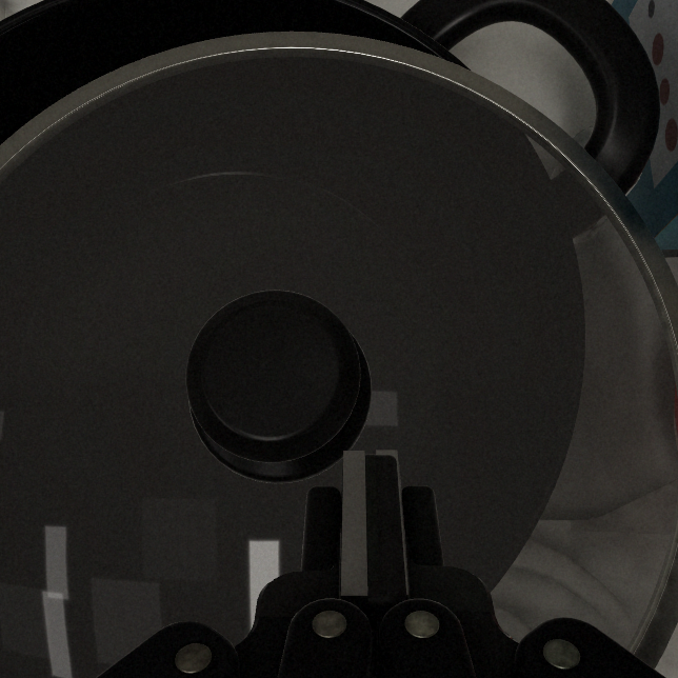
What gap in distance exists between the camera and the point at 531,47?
420 millimetres

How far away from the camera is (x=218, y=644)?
0.119m

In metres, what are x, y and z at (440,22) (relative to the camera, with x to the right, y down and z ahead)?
(0.038, -0.119, 0.313)

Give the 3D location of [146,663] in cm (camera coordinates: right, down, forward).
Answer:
(-2.6, 4.3, 11.6)

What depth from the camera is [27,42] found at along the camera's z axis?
314 mm

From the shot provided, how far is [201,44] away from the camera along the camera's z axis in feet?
0.971

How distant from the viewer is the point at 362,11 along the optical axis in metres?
0.304

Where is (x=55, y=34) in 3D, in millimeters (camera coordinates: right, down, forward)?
(-107, -115, 317)

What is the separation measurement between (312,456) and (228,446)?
0.097 feet

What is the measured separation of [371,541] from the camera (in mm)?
139

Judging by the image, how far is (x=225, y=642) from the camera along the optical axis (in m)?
0.120

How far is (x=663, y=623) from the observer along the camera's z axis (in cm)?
25.0

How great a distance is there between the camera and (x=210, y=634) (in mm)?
121

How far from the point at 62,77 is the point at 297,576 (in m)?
0.268
